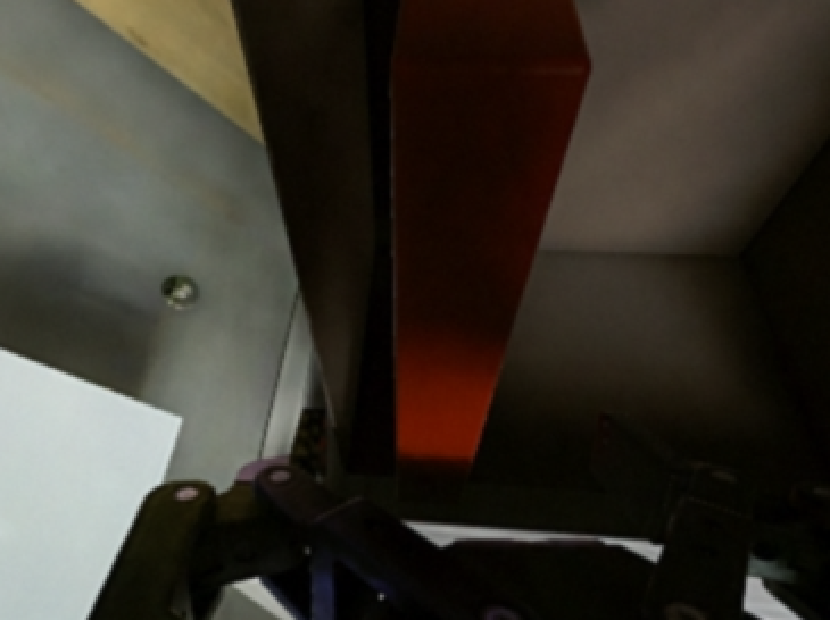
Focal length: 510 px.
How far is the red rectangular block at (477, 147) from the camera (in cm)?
11.2
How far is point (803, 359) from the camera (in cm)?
35.9
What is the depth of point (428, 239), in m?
0.14
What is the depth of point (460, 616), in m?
0.07
